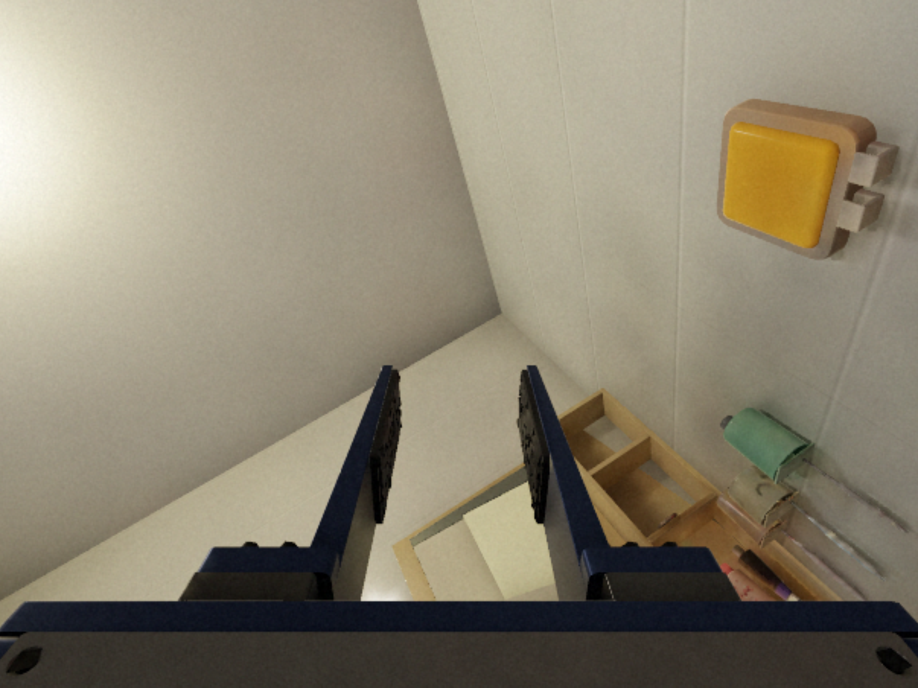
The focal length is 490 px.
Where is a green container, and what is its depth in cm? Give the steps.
Pixel: (760, 437)
Opposite edges: (747, 459), (777, 423)
Size in pixels = √((777 - 747)² + (459 - 423)²) = 47 px
Real size ≈ 7.9 cm
Distance from the camera = focal length · real size / size in pixels = 490 · 7.9 / 47 = 82.4 cm
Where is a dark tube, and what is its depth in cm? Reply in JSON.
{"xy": [775, 585], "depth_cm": 100.7}
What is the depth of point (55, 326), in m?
1.322
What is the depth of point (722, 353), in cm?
91.5
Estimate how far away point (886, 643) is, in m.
0.078
